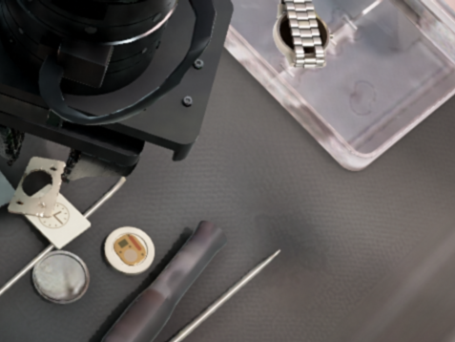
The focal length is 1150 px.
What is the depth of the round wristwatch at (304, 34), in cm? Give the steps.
Physical span ~ 3.0 cm
Edges: (272, 34), (332, 34)
Apparent span = 332 - 272 = 60 px
Depth = focal length * physical span / apparent span = 1150 * 3.0 / 60 = 57.5 cm
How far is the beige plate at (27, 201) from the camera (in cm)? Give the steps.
Physical span ~ 1.8 cm
Edges: (19, 182), (58, 192)
Apparent span = sqrt((58 - 19)**2 + (192 - 182)**2) = 40 px
Depth = focal length * physical span / apparent span = 1150 * 1.8 / 40 = 51.8 cm
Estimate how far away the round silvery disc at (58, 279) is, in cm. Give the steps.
Physical span ~ 2.4 cm
Edges: (42, 296), (80, 258)
Apparent span = sqrt((80 - 42)**2 + (296 - 258)**2) = 54 px
Depth = focal length * physical span / apparent span = 1150 * 2.4 / 54 = 51.1 cm
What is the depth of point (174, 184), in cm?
51.9
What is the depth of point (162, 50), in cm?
40.3
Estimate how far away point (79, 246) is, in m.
0.500
